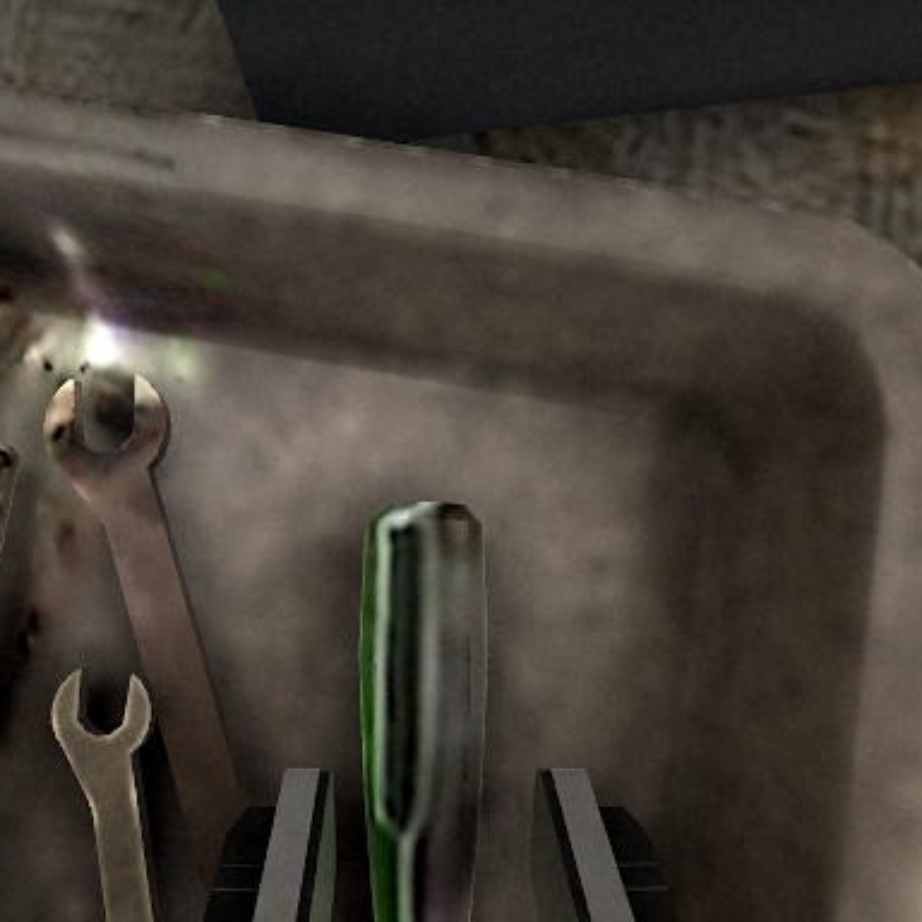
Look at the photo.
Question: Along the viewing direction, how far away is the green screwdriver near (402,767)?
Answer: 13.6 cm

Question: Along the viewing direction, how far away is the wrench near (126,807)?
Answer: 14.6 cm

Question: Along the viewing direction, how far away is the spot at pixel (123,272)?
Answer: 16.0 cm

Question: Along the viewing direction, how far away is the spot at pixel (97,740)?
Answer: 14.8 cm

Question: what's the side-to-side gap from the fingers to the green screwdriver near (402,767)
Answer: 0.5 cm to the left

